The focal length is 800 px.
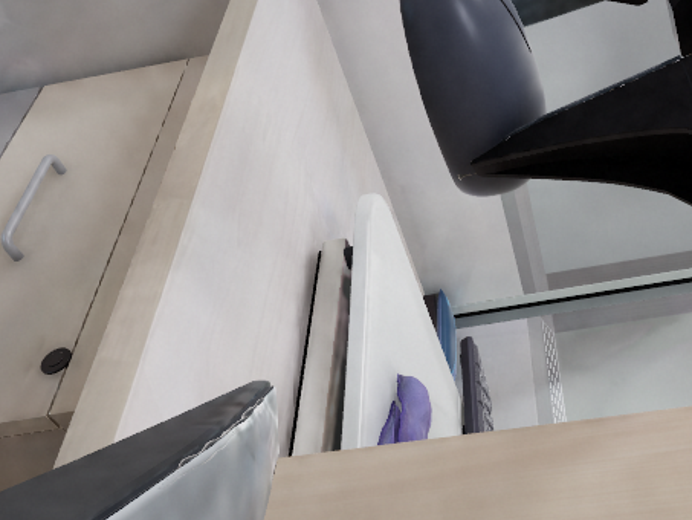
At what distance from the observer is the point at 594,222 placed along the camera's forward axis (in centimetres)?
99.0

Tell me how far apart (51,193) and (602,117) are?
605 millimetres

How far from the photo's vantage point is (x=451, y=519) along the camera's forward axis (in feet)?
1.002

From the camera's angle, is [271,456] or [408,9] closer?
[271,456]

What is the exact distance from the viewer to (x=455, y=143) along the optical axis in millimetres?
246

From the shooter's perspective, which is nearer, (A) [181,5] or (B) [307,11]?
(B) [307,11]

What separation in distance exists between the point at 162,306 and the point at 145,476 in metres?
0.348

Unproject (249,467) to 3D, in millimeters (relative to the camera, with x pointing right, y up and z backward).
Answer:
(-10, -23, -97)

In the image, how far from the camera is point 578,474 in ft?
0.985

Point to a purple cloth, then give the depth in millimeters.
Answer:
(420,413), 569 millimeters

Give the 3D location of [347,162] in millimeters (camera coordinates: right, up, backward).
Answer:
(4, 97, -799)

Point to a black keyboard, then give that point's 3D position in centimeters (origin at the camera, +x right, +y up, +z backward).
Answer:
(475,406), at (13.8, -15.0, -84.2)

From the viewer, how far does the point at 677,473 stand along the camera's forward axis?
28.8cm

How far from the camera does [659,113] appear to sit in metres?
0.203

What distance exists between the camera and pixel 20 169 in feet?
2.533

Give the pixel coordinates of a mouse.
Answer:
(463,75)

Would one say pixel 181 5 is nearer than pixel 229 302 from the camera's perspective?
No

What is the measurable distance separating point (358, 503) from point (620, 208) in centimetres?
74.8

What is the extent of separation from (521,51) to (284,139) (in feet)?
1.327

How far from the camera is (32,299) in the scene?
64.5 cm
